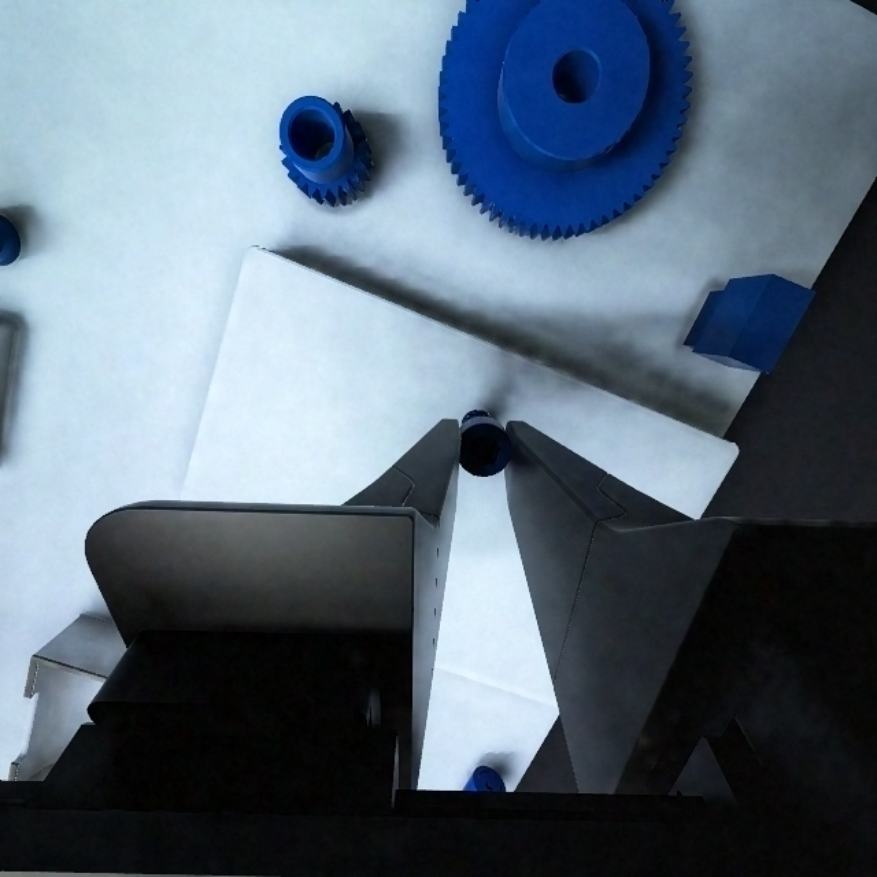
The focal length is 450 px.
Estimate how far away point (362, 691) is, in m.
0.04
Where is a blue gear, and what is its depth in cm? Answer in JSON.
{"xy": [602, 58], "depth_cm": 10.0}
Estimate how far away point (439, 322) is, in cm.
12.2
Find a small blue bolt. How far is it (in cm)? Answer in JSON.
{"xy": [488, 433], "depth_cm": 10.1}
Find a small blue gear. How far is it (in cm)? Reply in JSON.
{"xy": [309, 130], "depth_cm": 11.2}
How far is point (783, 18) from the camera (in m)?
0.11
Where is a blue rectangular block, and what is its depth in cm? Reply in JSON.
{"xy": [755, 324], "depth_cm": 10.9}
